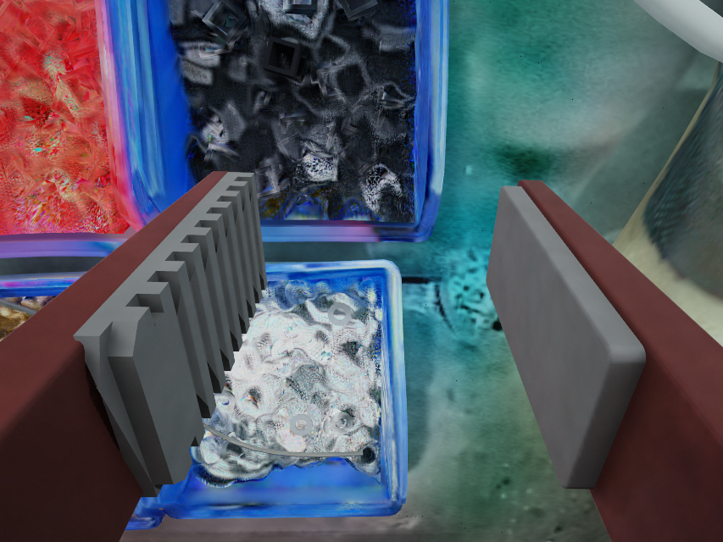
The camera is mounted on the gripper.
<question>how far behind the point at (336, 102), depth-wise, is the grey wire at (233, 441) in centimeters?</question>
<answer>about 3.1 cm</answer>
<question>How far is the point at (304, 428) from me, looking through this camera in centimeters?</question>
<answer>about 24.5 cm</answer>
<question>Camera distance of the point at (329, 430) in centimeters?</question>
<answer>about 24.4 cm</answer>
<question>Measured from the camera, is the point at (270, 389) farther than the point at (287, 149)?</question>
<answer>yes</answer>
<question>Say whether the point at (208, 515) is located less than 37 cm from the camera that shot this.</question>
<answer>yes</answer>
